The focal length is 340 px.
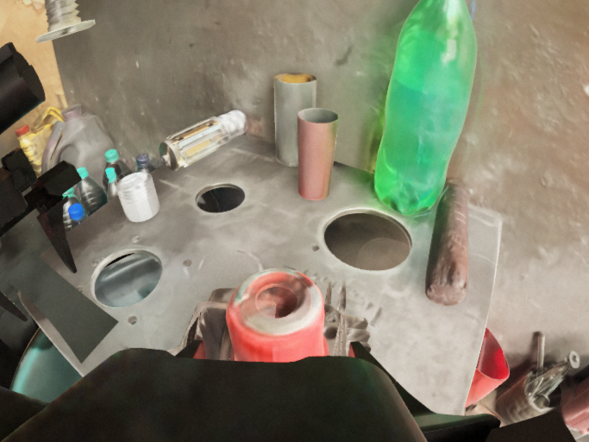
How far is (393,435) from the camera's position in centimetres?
2.5

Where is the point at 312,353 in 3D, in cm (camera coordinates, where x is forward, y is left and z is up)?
(12.4, -0.7, -5.2)

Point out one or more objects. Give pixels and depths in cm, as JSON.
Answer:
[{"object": "green plastic bottle", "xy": [433, 40], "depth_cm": 24.9}, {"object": "brown rod", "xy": [450, 214], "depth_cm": 32.9}, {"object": "dusty red tube", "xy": [318, 129], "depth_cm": 33.4}]

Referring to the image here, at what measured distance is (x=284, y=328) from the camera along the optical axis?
0.112m

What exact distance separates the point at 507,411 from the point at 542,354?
4.91 inches

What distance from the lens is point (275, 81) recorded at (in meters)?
0.390

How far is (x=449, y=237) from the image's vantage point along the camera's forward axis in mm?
301

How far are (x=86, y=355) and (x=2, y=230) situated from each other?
0.143 metres

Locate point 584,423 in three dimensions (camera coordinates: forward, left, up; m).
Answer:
(0.311, -0.445, -0.306)

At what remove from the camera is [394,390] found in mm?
38

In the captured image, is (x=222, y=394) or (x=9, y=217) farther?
(x=9, y=217)

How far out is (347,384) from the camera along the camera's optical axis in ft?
0.115

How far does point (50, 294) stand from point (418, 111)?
409 mm

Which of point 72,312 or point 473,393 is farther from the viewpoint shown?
point 473,393

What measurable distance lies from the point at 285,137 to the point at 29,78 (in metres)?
0.307

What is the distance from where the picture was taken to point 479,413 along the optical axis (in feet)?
1.568

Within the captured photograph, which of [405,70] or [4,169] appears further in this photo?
[405,70]

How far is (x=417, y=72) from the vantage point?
272mm
